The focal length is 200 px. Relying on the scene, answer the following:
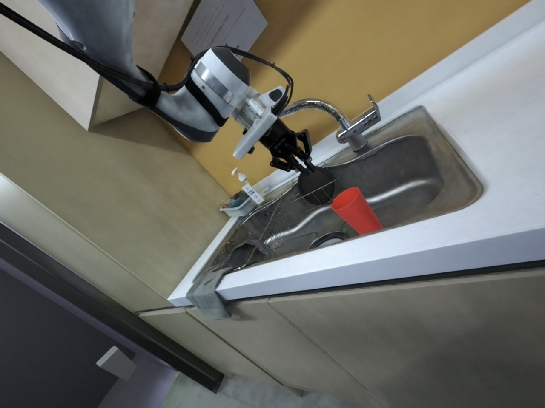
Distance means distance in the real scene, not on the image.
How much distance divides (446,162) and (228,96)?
0.41m

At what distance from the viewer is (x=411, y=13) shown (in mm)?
550

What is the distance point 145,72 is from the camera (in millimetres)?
303

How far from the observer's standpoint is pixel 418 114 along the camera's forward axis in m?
0.58

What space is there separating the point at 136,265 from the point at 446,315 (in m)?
0.91

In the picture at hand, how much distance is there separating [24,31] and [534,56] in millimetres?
1341

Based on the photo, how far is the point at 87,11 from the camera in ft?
0.66

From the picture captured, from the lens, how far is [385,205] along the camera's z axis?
0.67 meters

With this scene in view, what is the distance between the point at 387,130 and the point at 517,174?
1.489ft

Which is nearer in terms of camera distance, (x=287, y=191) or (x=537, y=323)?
(x=537, y=323)

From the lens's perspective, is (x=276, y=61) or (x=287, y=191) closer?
(x=276, y=61)

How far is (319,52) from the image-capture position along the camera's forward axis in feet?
2.20

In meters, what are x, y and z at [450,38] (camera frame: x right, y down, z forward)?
(0.482, -0.451, 0.552)

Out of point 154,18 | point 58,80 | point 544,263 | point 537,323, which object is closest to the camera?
point 544,263

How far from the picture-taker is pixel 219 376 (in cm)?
144.7

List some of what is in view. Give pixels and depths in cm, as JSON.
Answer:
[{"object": "faucet", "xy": [347, 134], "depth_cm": 65.3}, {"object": "red cup", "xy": [355, 202], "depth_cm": 52.5}, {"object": "cabinet door", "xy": [296, 366], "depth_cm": 75.6}, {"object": "white plastic tray", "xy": [247, 206], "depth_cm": 100.3}, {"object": "grey cloth", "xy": [208, 294], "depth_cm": 58.7}]

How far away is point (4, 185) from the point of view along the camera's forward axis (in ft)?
2.21

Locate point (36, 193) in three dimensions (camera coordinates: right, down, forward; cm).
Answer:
(-76.0, -3.4, 65.7)
